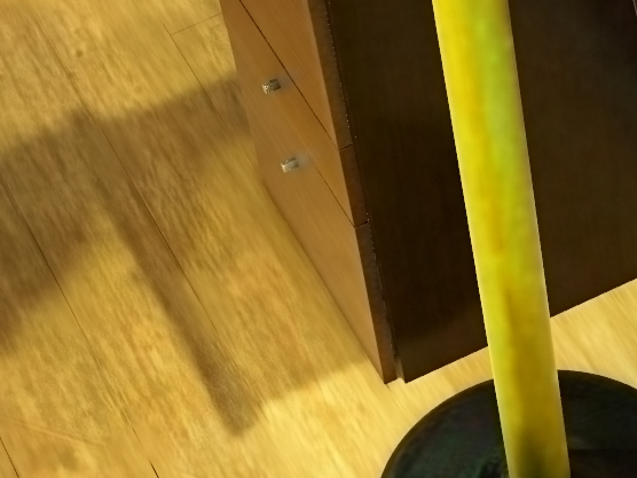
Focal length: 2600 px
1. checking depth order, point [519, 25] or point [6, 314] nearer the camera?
Point [519, 25].
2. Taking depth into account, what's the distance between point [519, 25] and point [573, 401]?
45 centimetres.
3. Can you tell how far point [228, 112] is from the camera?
321 centimetres.
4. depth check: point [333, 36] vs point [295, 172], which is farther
Point [295, 172].
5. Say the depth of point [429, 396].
288 centimetres.
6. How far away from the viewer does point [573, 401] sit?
280 centimetres.
